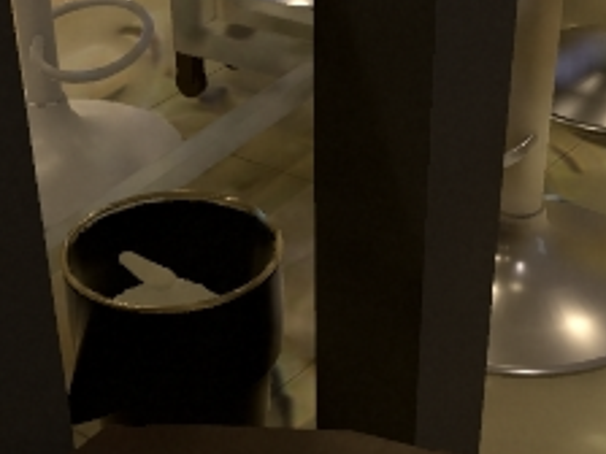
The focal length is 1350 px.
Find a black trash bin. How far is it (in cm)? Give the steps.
Position in the image: (217, 306)
Endpoints: (64, 310), (283, 307)
Apparent size = √((283 − 64)² + (310 − 307)²) = 219 px
Actual size ≈ 21.2 cm
Depth = focal length × actual size ÷ apparent size = 1350 × 21.2 ÷ 219 = 130.7 cm
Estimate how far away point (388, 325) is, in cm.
117.1
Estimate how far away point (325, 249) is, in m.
1.182
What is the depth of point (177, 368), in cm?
127.7
